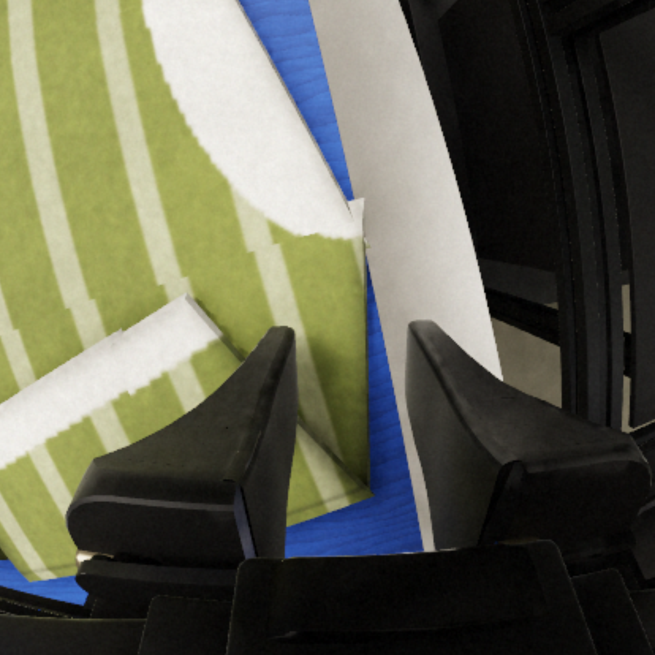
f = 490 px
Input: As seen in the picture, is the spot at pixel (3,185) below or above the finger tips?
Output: Above
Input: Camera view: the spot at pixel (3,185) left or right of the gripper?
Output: Left
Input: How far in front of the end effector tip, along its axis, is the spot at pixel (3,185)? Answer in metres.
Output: About 0.013 m
